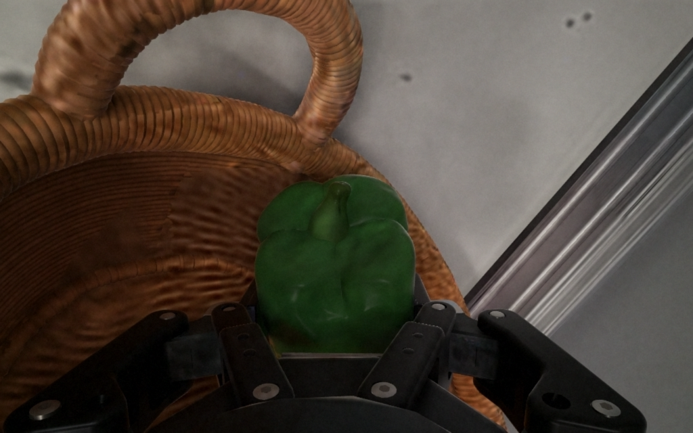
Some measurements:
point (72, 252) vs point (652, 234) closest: point (72, 252)
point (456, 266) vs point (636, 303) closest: point (456, 266)
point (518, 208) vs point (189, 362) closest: point (189, 362)
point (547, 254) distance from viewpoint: 405 millimetres
